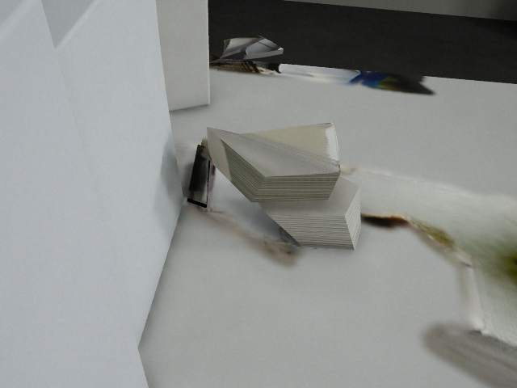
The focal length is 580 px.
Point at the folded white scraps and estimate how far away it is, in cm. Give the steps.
Pixel: (237, 44)
Edges: (223, 50), (277, 45)
Apparent size = sqrt((277 - 223)**2 + (50 - 45)**2) = 54 px
True size ~ 7.0 cm
Distance = focal length * true size / apparent size = 580 * 7.0 / 54 = 75.2 cm
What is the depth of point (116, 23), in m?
0.326
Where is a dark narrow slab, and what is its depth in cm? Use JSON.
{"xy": [197, 180], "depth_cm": 51.4}
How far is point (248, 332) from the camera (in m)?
0.393
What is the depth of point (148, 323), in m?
0.393
